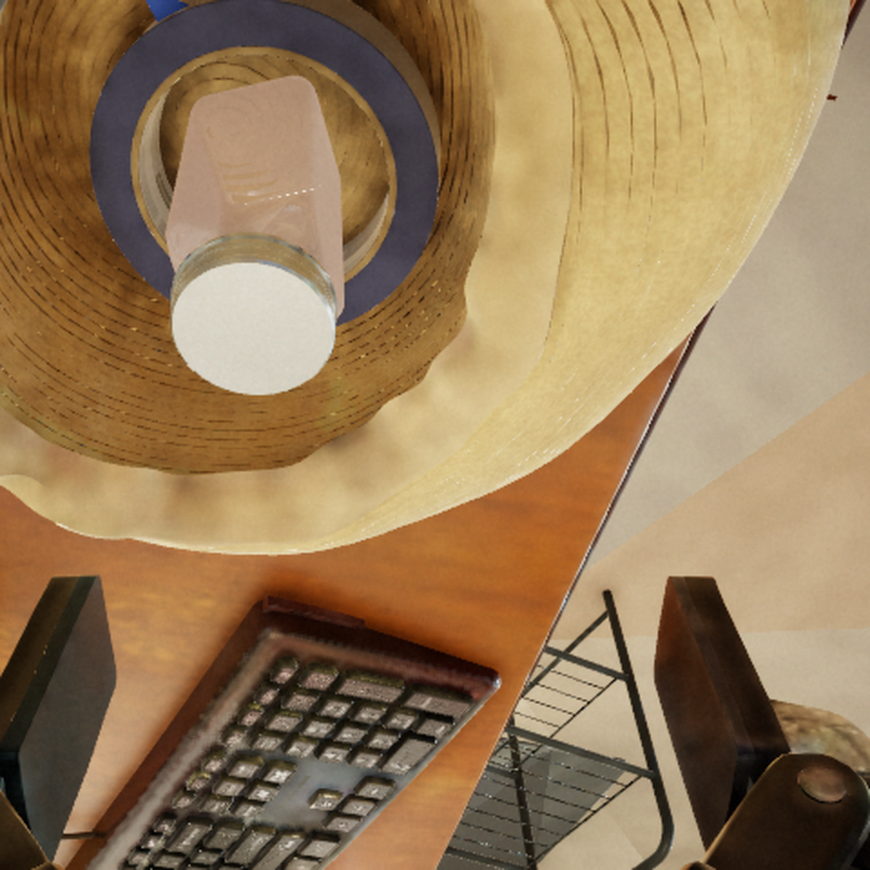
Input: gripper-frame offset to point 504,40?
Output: 3 centimeters right, 7 centimeters up, 12 centimeters forward.
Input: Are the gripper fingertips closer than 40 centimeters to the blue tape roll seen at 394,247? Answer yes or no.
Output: Yes.
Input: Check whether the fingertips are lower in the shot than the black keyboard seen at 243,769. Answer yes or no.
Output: No.
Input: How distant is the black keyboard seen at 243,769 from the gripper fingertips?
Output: Approx. 40 centimeters.
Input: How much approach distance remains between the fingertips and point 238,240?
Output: Approx. 11 centimeters.
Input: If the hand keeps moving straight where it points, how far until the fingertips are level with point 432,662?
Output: Approx. 26 centimeters.
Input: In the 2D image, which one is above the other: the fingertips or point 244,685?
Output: The fingertips.
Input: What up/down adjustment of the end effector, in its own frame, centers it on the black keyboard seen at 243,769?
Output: 30 centimeters down.
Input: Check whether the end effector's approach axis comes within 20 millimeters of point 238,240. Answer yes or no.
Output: No.
